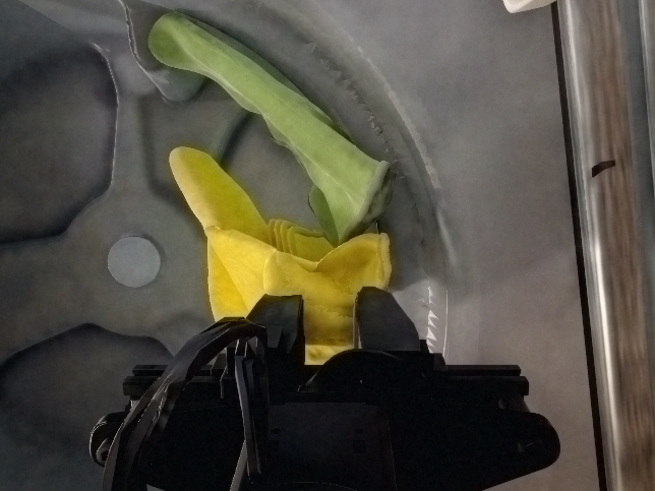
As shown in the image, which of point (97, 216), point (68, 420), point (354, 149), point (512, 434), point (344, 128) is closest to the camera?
point (512, 434)

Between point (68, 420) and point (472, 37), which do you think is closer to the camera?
point (472, 37)

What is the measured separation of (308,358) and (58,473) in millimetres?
184

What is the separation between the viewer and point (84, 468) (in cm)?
30.9

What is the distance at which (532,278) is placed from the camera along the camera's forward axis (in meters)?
0.20

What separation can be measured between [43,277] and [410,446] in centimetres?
23.1

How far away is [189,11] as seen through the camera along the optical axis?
0.21 metres

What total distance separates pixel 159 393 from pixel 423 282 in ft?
0.50

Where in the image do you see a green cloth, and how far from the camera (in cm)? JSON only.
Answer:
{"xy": [326, 159], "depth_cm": 17.2}

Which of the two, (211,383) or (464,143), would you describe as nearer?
(211,383)

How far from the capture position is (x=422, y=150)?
0.620 feet

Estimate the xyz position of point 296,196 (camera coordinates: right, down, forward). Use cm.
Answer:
(-1.6, -2.6, 30.9)

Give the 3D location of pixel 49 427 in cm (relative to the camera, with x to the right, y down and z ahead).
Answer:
(-14.8, 9.7, 31.9)

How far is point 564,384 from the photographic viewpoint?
203 mm

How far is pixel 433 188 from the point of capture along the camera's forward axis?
19.2 centimetres

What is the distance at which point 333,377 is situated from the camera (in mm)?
134

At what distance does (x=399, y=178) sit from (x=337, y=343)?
6.9 centimetres

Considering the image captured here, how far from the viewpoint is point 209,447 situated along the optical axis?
128 millimetres
